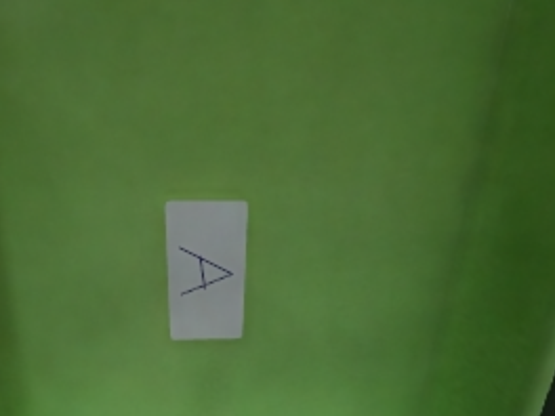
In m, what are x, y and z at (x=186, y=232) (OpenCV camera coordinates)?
(-0.046, 0.010, 0.186)

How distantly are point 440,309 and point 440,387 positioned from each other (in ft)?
0.138

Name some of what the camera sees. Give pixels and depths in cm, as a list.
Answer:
- white paper card [204,278]: 19.7 cm

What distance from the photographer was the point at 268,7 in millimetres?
161

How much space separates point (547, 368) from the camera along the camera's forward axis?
19.1 cm

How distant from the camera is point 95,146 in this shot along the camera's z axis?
0.546 ft

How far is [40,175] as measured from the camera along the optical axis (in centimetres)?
16.6

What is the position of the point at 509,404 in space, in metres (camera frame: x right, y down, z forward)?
(0.092, 0.083, 0.203)

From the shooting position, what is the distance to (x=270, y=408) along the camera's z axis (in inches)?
9.27

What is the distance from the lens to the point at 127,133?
167mm

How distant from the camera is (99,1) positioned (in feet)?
0.483

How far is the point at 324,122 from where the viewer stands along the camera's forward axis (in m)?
0.182
